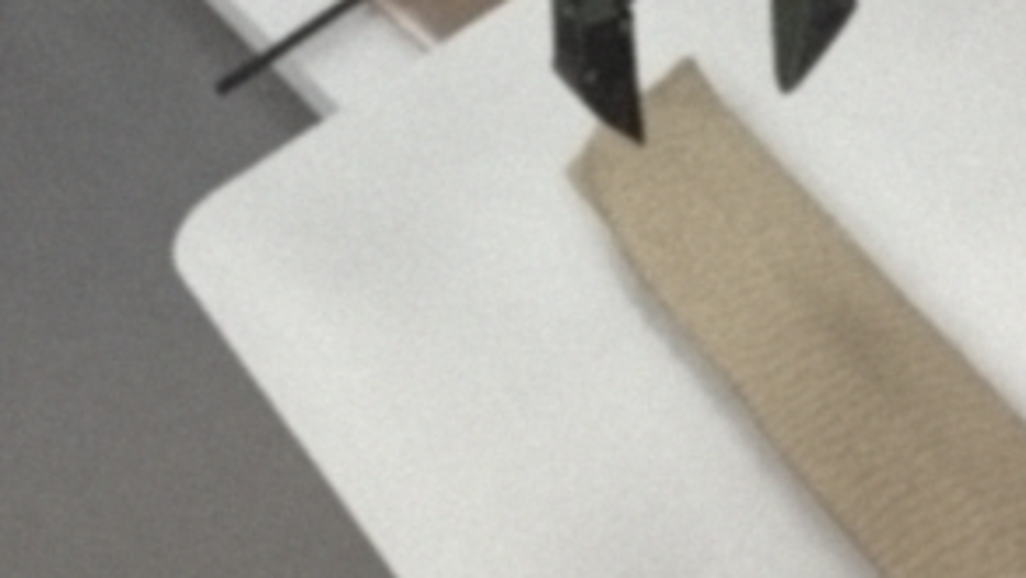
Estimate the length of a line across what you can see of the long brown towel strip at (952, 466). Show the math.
True size ≈ 9.0 cm
Opposite edges: (861, 552), (1014, 409)
Size in pixels = sqrt((1014 - 861)^2 + (552 - 409)^2) = 209 px
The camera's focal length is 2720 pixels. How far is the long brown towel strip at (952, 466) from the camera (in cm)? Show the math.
Distance = focal length * true size / size in pixels = 2720 * 9.0 / 209 = 117.1 cm
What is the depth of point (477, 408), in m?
1.242
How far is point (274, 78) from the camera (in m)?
2.725
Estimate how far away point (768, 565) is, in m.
1.126
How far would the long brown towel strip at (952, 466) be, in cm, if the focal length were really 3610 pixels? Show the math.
Distance = focal length * true size / size in pixels = 3610 * 9.0 / 209 = 155.5 cm
